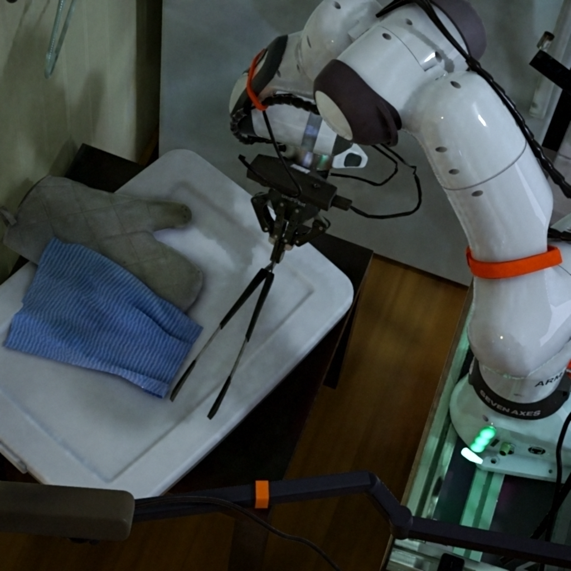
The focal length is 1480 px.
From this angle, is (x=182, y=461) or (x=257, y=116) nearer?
(x=257, y=116)

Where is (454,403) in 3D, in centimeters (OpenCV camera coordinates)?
(23.4, 16.3, 204.6)

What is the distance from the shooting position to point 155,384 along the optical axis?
2.236m

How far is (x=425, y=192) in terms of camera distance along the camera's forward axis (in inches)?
111.01

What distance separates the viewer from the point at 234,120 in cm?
205.0

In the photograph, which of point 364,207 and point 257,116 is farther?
point 364,207

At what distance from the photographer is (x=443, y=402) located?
2.065 metres

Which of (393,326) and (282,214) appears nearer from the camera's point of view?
(282,214)

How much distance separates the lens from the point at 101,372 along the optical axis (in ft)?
7.401

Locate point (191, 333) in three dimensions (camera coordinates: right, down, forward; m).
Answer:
(-0.146, 0.075, 2.299)

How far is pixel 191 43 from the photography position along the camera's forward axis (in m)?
2.697

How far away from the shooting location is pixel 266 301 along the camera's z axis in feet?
7.694

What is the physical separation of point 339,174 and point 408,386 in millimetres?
831

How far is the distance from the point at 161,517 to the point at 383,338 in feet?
5.053

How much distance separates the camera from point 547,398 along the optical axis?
192.5 cm

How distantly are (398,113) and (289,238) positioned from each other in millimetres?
636

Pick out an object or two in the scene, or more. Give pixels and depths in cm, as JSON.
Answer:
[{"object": "blue cloth", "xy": [62, 318], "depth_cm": 229.0}, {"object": "gray oven mitt", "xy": [123, 240], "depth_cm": 233.5}, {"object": "light blue clothes hanger", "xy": [48, 74], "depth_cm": 208.4}]

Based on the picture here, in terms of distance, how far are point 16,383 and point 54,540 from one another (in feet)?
1.932
